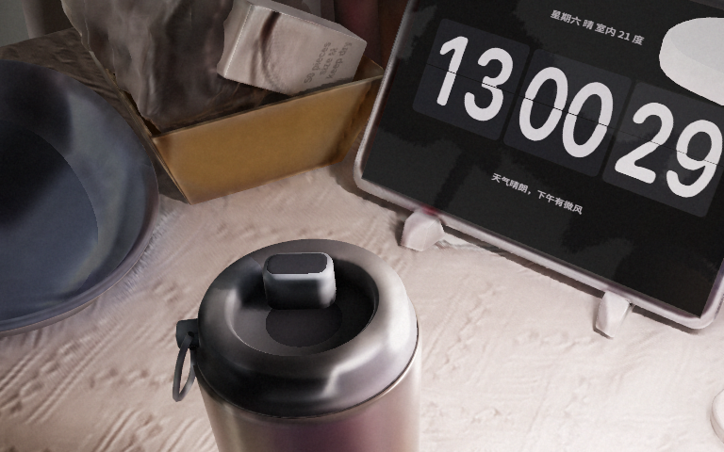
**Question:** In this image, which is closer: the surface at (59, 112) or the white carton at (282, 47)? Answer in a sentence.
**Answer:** The white carton at (282, 47) is nearer the lens.

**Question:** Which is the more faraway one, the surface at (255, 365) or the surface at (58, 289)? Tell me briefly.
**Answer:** The surface at (58, 289), I'd say.

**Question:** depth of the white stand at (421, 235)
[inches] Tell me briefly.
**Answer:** Maybe 29.1 inches.

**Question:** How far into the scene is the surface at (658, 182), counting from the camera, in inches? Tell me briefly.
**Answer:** Looks like 26.7 inches.

